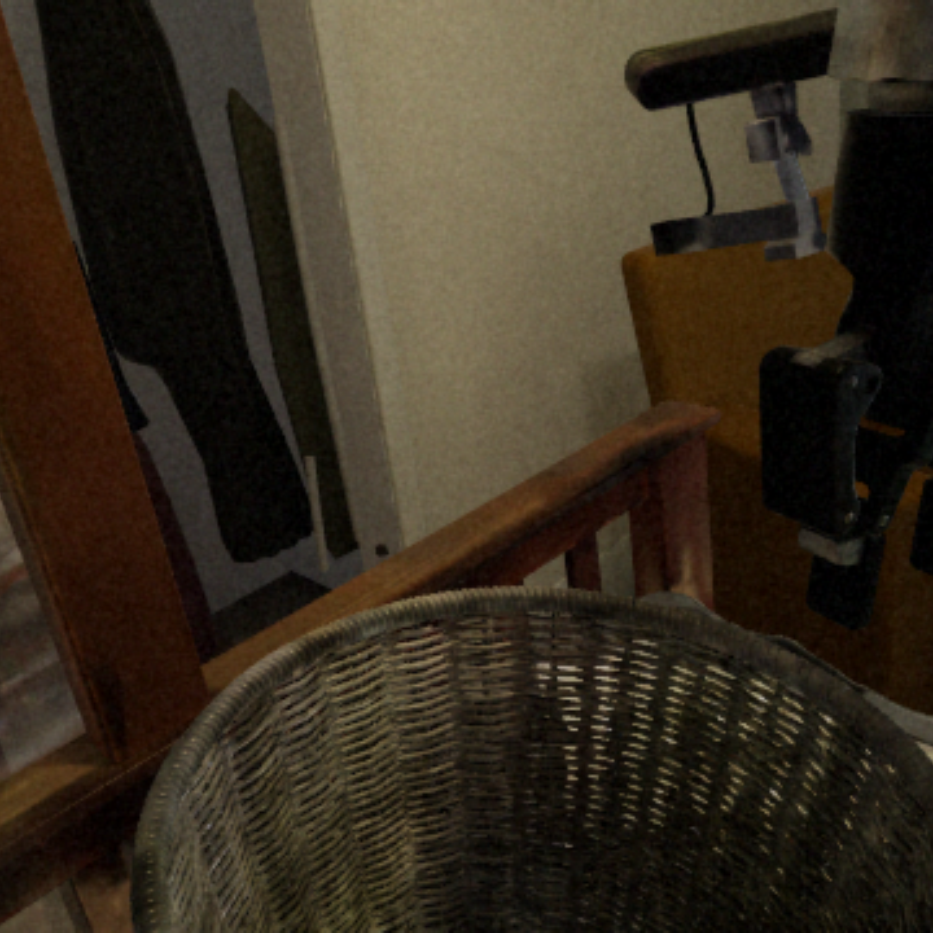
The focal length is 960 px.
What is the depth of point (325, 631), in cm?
44.5
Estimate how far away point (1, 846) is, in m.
0.557
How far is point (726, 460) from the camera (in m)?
1.541
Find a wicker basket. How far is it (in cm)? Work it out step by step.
Position in the image: (923, 812)
Opposite edges: (166, 759), (929, 759)
Size in pixels = 929 - 166 = 763 px
True size ~ 28.4 cm
Distance from the camera = focal length * true size / size in pixels = 960 * 28.4 / 763 = 35.7 cm
